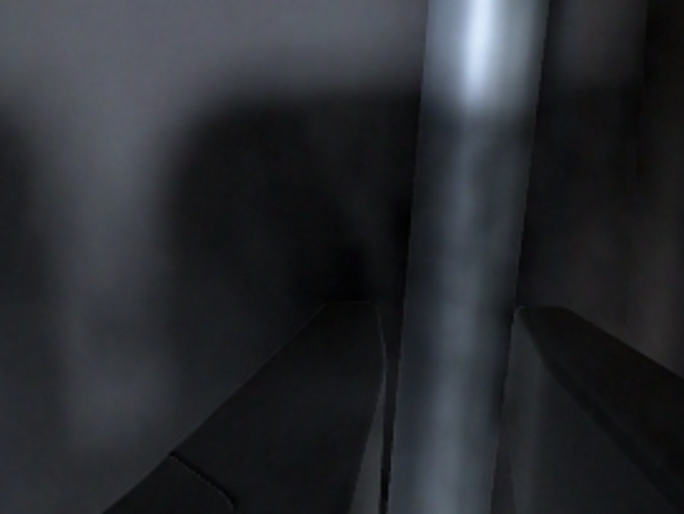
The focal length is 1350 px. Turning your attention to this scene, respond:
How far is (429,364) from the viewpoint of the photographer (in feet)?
0.347

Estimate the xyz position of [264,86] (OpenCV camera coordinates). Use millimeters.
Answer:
(-6, -12, 98)

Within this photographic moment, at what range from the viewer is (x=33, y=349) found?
0.329ft

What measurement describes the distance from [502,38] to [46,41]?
0.031 meters

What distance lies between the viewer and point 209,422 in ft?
0.261

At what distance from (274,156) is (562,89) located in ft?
0.081

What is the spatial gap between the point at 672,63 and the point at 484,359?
0.028m

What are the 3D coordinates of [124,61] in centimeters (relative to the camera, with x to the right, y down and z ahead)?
(-1.5, -1.4, 9.3)

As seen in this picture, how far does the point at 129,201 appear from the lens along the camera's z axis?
9.8cm

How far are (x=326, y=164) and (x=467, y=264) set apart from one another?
0.013m

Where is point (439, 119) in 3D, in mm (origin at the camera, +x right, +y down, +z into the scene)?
(7, -10, 98)

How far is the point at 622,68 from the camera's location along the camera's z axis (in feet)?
0.360

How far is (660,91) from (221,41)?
0.037 m

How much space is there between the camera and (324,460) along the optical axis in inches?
2.94

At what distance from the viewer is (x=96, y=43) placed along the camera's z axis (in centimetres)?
9.2

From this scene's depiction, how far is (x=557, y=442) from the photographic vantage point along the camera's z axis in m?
0.091

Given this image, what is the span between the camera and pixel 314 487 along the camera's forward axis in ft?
0.233
